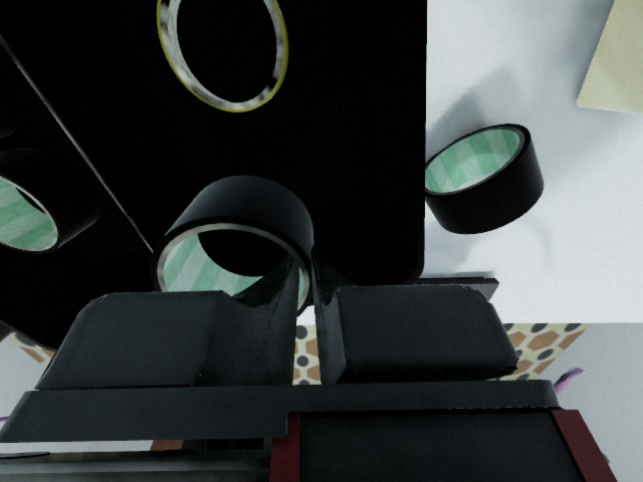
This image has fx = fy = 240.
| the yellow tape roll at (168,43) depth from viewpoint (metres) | 0.160 |
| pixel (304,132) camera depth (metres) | 0.215 |
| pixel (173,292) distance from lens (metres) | 0.032 |
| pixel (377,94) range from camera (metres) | 0.173 |
